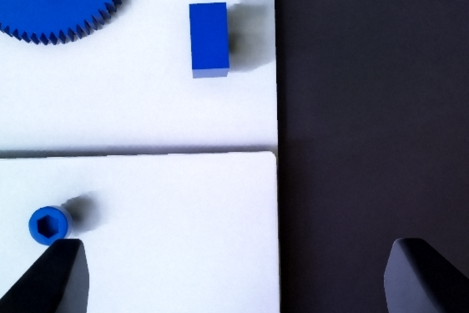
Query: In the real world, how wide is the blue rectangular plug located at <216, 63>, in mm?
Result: 12mm.
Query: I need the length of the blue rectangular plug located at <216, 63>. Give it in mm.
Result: 24mm.
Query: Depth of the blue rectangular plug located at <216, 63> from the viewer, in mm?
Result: 182mm.
